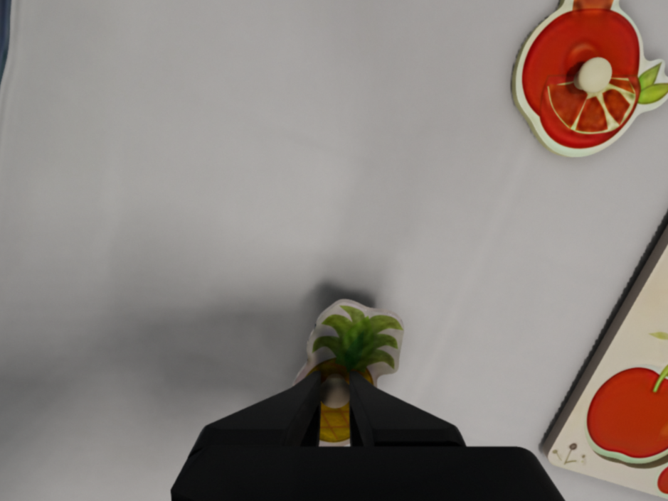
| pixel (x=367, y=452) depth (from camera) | 7.4 cm. |
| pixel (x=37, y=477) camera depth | 21.0 cm. |
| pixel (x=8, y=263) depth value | 18.3 cm. |
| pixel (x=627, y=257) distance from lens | 18.0 cm. |
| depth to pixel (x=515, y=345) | 19.0 cm. |
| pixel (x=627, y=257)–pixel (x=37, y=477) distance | 32.8 cm. |
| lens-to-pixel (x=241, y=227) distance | 17.9 cm. |
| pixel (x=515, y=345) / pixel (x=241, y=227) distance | 14.8 cm. |
